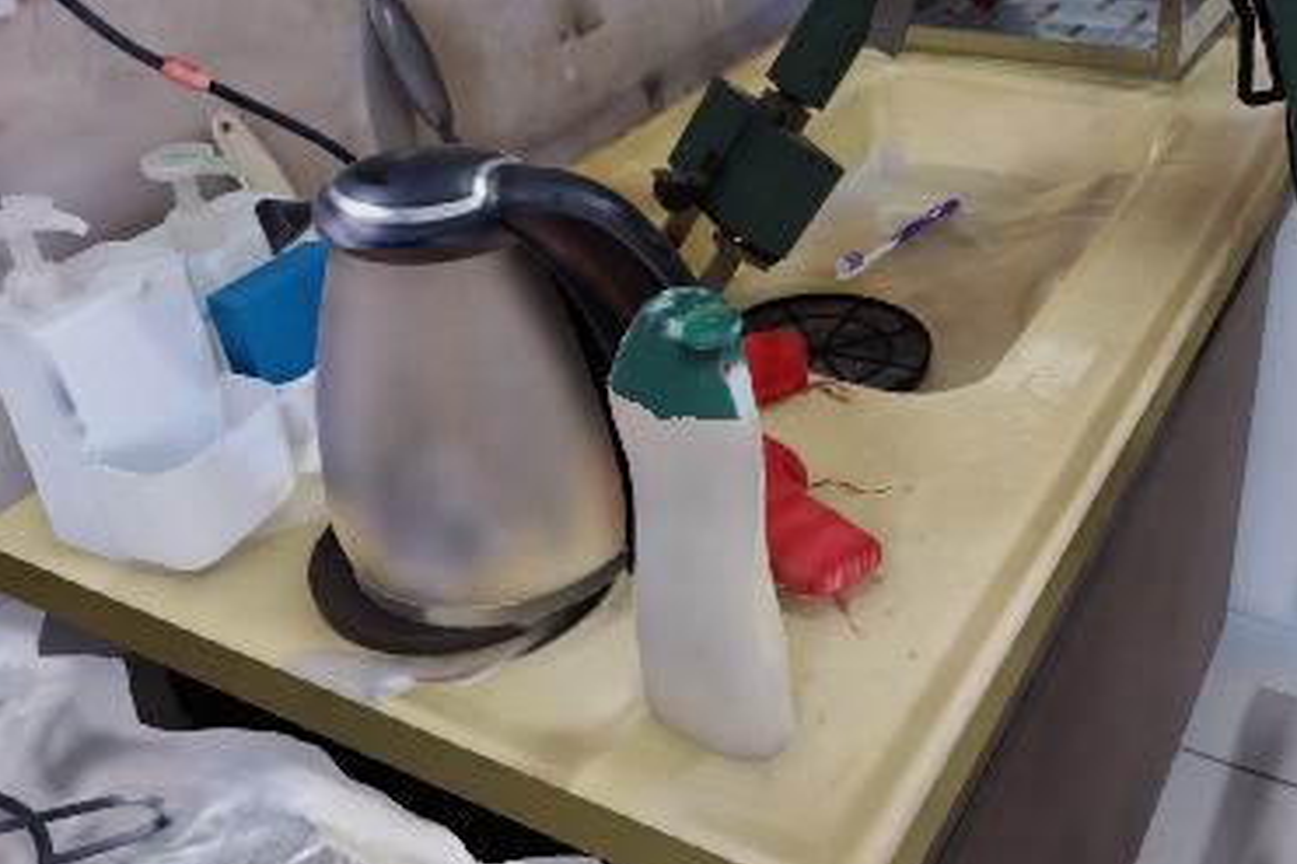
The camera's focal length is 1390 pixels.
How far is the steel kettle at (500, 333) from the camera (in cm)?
63.6
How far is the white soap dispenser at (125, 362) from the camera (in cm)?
67.5
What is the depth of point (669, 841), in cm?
54.4
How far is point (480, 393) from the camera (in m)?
0.594
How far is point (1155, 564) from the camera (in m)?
1.307
